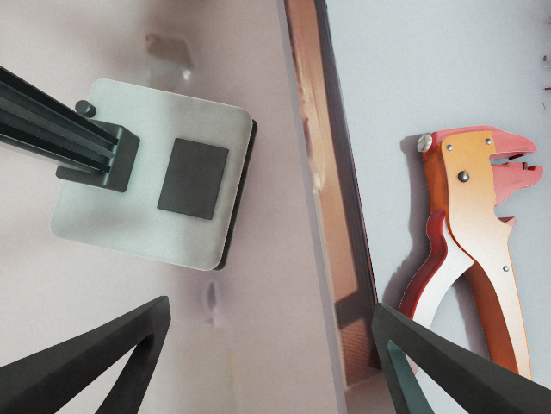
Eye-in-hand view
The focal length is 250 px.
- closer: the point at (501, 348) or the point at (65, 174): the point at (501, 348)
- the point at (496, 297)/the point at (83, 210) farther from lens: the point at (83, 210)
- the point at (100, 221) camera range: 659 mm
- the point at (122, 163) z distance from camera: 626 mm
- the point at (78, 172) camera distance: 586 mm
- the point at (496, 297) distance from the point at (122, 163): 721 mm
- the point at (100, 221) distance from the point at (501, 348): 787 mm
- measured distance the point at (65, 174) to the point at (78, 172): 32 mm
